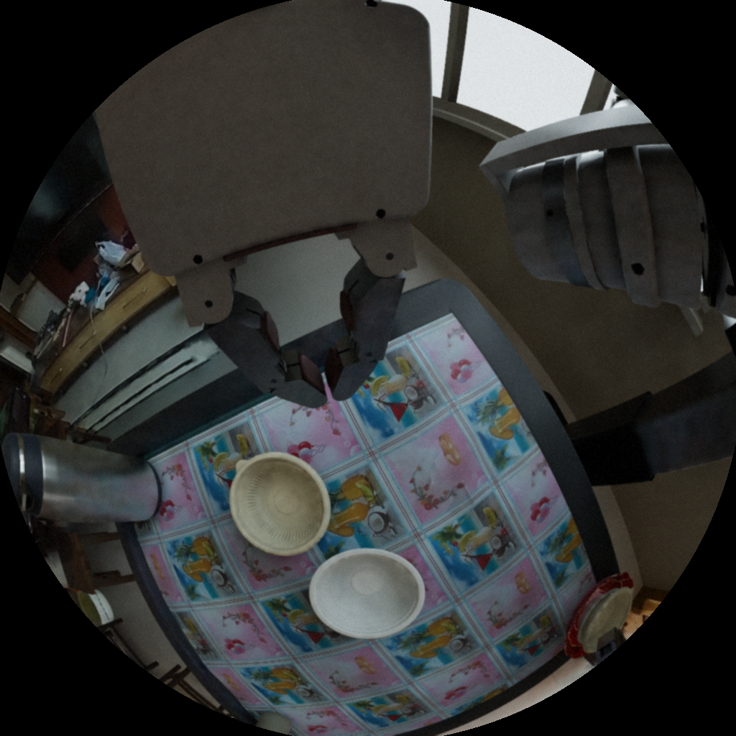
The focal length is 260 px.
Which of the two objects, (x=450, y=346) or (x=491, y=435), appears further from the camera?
(x=450, y=346)

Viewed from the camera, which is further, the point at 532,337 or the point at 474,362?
the point at 532,337

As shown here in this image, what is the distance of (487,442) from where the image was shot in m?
0.375

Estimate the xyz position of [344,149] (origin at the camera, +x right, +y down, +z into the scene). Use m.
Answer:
(-0.010, -0.098, 0.087)

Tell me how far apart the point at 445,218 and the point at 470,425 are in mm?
1342

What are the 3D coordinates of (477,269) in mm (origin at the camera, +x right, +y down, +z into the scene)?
(617, -552, 1296)

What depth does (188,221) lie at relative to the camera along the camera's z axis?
85 mm

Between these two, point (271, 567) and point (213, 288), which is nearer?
point (213, 288)

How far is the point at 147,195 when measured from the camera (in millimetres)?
66

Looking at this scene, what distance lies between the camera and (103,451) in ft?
0.806

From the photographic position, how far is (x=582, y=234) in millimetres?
84

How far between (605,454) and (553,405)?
0.537 meters

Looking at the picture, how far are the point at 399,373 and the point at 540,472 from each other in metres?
0.306

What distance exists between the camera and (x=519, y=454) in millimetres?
365

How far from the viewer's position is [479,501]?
1.113 feet

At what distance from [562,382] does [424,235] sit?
1.242 m

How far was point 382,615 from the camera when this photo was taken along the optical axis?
0.825 ft
